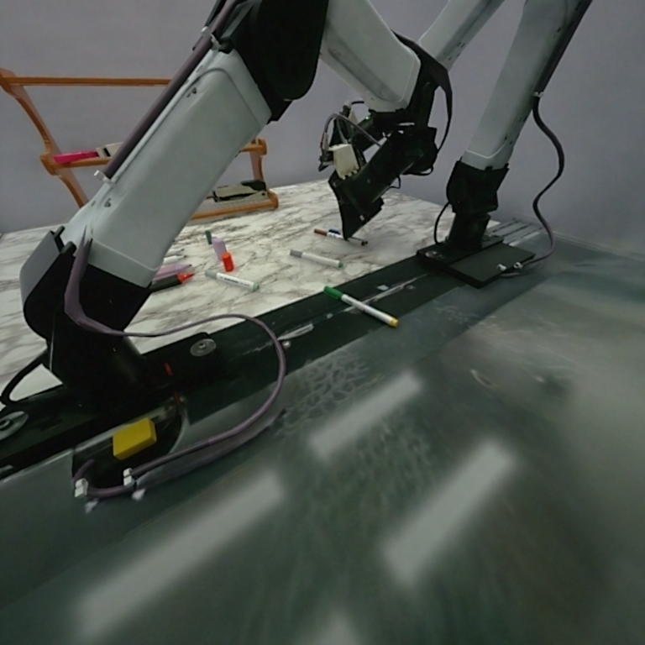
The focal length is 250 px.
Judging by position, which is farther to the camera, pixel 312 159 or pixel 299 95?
pixel 312 159

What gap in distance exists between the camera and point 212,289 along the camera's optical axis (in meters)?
0.450

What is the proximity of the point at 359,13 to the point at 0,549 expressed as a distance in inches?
21.61

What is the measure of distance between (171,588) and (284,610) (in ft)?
0.255

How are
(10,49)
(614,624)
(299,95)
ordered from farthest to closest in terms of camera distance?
(10,49) → (299,95) → (614,624)

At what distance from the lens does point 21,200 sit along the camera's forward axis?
2.231 ft

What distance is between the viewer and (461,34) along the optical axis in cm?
38.9

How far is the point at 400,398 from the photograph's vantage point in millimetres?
276

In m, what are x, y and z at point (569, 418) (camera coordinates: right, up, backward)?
(0.251, -0.098, -0.256)

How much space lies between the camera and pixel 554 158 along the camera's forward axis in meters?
0.584

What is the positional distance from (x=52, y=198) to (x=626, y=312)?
1.303 meters

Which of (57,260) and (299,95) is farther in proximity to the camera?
(299,95)

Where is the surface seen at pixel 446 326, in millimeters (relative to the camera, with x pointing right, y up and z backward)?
(179, -5, -364)

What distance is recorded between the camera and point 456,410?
26.5cm

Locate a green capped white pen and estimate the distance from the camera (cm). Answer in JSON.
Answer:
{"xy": [367, 308], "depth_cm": 38.2}

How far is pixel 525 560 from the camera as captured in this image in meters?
0.178

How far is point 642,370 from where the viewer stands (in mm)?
299

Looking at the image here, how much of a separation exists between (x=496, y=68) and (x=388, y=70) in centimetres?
55.6
